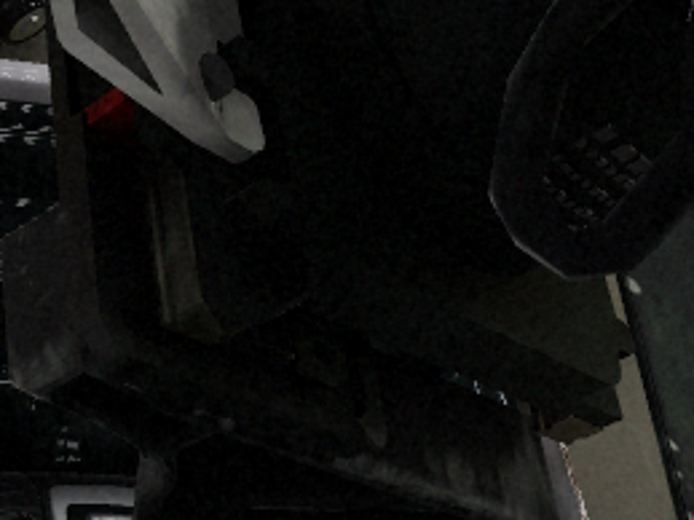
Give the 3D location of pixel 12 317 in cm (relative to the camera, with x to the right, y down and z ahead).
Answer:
(-3.9, 0.7, 18.9)

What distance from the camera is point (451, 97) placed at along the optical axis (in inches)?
7.72

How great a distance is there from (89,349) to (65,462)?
0.584ft

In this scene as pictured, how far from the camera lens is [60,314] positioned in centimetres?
18.3

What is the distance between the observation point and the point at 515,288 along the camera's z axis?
0.728 feet

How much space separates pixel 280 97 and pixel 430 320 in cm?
3.4

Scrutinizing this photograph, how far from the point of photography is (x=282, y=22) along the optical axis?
203mm

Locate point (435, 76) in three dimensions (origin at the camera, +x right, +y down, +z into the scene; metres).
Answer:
(0.010, -0.022, 0.196)

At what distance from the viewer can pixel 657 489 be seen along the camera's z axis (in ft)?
1.56

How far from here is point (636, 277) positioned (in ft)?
1.68

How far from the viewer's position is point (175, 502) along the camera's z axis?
10.74 inches

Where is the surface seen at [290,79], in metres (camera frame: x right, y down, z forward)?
(-0.007, -0.022, 0.199)

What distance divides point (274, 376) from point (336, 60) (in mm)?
39

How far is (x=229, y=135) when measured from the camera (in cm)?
18.6

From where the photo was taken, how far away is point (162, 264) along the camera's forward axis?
0.612 feet
